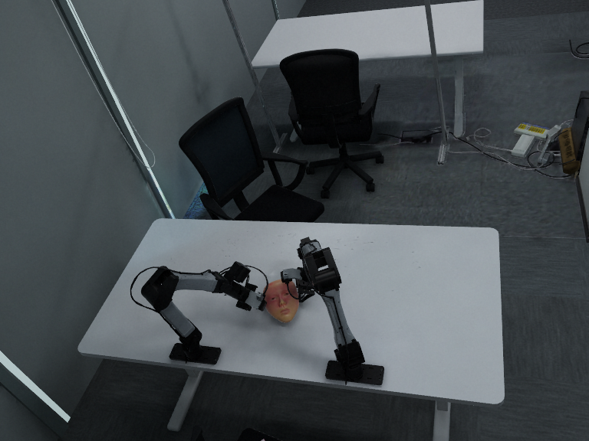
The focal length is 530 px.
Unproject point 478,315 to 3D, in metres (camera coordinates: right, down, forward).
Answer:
(0.665, 0.346, 1.932)

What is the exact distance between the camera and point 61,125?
2774mm

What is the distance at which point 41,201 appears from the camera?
265.4 centimetres

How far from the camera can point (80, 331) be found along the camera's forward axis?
2.954m

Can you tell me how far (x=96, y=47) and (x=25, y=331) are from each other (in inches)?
62.33

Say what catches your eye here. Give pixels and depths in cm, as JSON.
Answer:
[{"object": "office chair", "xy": [223, 157], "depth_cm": 294.5}]

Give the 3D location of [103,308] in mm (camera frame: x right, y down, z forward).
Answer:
(-834, 387, 2333)

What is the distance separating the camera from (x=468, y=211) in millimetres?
3431

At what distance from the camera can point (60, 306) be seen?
2.799 m

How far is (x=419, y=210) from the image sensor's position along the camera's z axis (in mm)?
3526

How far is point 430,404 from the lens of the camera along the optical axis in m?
2.544

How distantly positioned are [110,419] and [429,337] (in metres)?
1.846

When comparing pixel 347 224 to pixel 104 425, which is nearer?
pixel 347 224

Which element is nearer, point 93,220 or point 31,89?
point 31,89

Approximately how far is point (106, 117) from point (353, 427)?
2180 millimetres

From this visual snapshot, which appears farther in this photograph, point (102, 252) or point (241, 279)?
point (102, 252)

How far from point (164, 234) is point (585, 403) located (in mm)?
2105

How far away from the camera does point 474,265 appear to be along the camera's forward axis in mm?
2104
